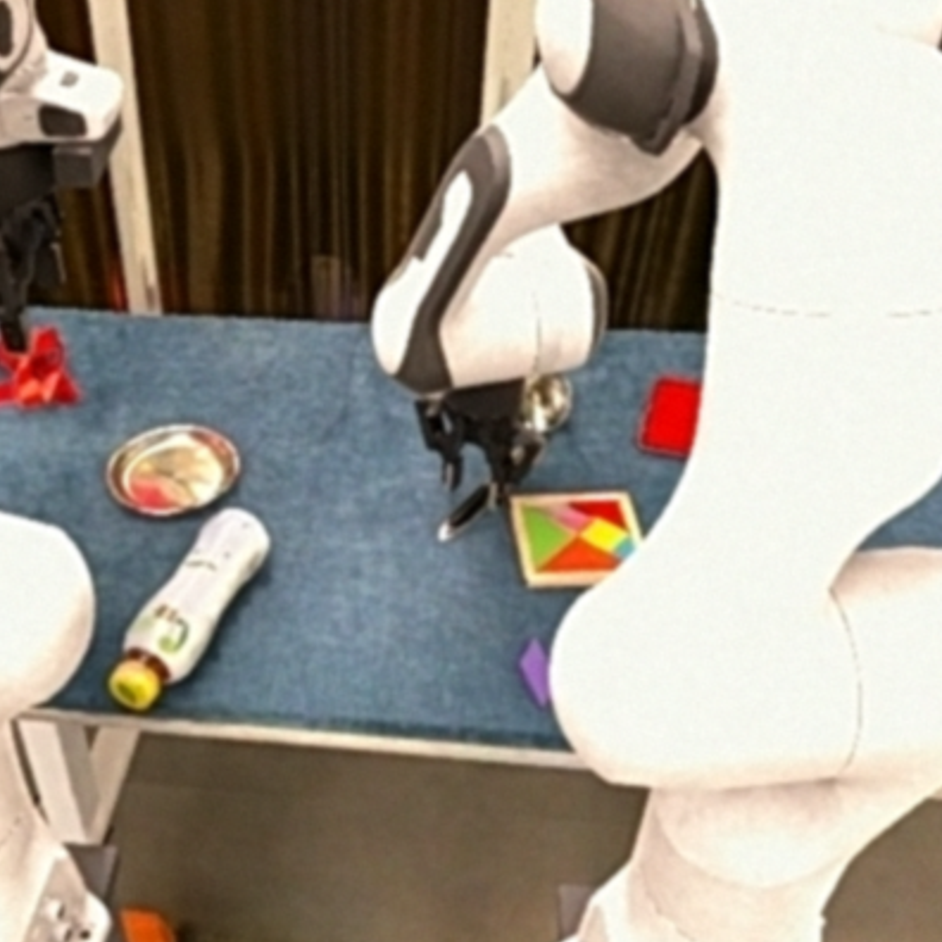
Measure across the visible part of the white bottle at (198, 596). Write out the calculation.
Actual span: about 5.2 cm
Edges: (171, 578), (220, 611)
Span in pixels = sqrt((220 - 171)^2 + (611 - 578)^2) = 59 px
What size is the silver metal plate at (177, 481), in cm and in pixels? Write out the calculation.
Actual span: about 13.5 cm
Edges: (107, 469), (237, 469)
Span in pixels = 237 - 107 = 130 px
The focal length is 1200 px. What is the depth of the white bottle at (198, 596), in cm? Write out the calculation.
Depth = focal length * actual span / span in pixels = 1200 * 5.2 / 59 = 105.8 cm
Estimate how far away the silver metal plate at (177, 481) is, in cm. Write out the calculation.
Depth = focal length * actual span / span in pixels = 1200 * 13.5 / 130 = 124.6 cm
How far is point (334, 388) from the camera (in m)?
1.36
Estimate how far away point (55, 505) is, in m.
1.22
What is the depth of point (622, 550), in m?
1.15
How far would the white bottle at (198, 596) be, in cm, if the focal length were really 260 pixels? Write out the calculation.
Depth = focal length * actual span / span in pixels = 260 * 5.2 / 59 = 22.9 cm
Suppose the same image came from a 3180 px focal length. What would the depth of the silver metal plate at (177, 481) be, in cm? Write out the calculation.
Depth = focal length * actual span / span in pixels = 3180 * 13.5 / 130 = 330.2 cm
